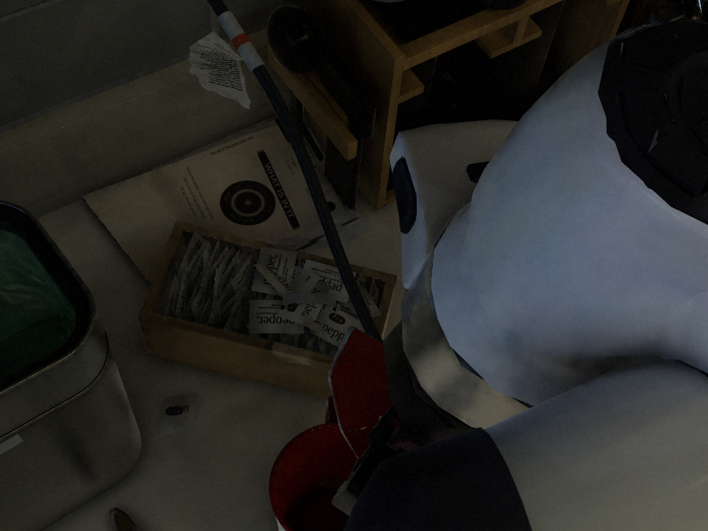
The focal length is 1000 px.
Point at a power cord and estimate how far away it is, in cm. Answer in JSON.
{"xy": [215, 3], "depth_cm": 64.9}
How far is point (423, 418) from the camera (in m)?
0.425
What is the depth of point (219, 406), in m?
0.784
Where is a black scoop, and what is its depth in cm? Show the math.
Position in the image: (287, 46)
Endpoints: (276, 8), (313, 70)
Size in pixels = √((313 − 276)² + (70 − 8)²) = 72 px
Physical size ≈ 5.2 cm
Depth = focal length × physical size / size in pixels = 1000 × 5.2 / 72 = 72.2 cm
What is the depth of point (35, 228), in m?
0.593
